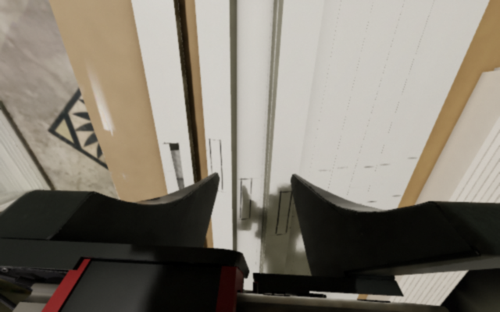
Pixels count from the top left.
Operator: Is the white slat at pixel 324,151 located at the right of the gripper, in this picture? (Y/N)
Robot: Y
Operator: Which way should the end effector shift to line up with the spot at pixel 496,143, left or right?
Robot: right
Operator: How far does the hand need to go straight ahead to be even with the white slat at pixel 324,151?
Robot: about 8.8cm
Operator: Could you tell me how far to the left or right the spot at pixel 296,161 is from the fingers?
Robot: 5.7cm right
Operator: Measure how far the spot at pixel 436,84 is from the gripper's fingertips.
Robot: about 31.8cm
